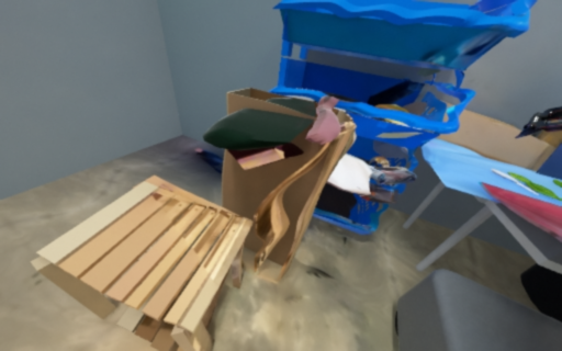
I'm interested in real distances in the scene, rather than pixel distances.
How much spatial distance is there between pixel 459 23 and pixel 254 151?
0.540 m

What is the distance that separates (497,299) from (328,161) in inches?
22.12

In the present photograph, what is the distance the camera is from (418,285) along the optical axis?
503mm

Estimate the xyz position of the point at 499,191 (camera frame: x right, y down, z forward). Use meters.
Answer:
(0.602, 0.044, 0.473)

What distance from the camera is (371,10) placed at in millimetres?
415

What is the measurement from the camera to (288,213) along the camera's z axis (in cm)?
52.7

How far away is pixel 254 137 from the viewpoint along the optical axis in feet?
0.857

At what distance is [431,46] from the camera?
0.434 m

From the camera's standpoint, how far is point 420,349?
1.322 feet

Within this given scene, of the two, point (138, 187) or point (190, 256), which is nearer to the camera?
point (190, 256)

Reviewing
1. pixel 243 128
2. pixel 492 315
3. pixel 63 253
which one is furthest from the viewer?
pixel 492 315

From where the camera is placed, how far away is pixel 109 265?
1.085ft

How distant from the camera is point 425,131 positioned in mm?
509

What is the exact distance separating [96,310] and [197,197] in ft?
1.222

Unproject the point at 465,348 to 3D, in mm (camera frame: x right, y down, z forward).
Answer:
(362, 338, 337)

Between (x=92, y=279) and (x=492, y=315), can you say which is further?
(x=492, y=315)

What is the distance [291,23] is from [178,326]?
0.770 meters
